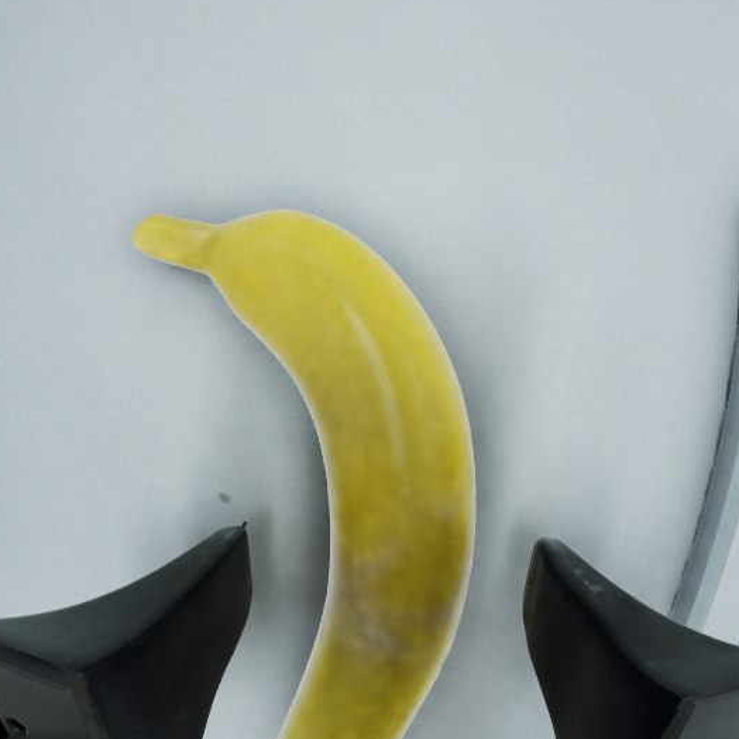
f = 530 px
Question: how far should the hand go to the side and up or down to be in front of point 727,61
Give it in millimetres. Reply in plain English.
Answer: The move is 110 mm right and 142 mm up.

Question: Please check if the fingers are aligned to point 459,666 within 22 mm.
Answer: no

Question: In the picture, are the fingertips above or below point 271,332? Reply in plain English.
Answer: The fingertips appear below point 271,332 in the picture.

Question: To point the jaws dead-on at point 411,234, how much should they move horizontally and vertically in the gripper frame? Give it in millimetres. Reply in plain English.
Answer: The move is 4 mm right and 75 mm up.

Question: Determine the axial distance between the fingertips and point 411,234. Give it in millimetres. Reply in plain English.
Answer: About 34 mm along the axis.

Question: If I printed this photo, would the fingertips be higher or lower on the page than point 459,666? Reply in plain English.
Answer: In the photo, the fingertips appear higher than point 459,666.

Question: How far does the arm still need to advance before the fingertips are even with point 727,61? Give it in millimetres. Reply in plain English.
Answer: 46 mm.

